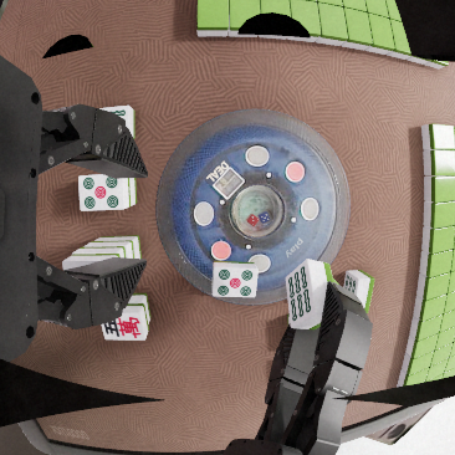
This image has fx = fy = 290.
> Tell me the along-axis distance from the gripper's tips to the point at 389,19. Reply in plain English.
I'd say 10.0 cm.
> Tell me the along-axis distance from the gripper's tips to the point at 343,18. Reply in plain English.
I'd say 8.7 cm.
> Tell me the along-axis distance from the gripper's tips to the point at 349,47. Reply in plain English.
I'd say 11.8 cm.
> Is the point at 349,47 further left than the gripper is? (yes/no)
No
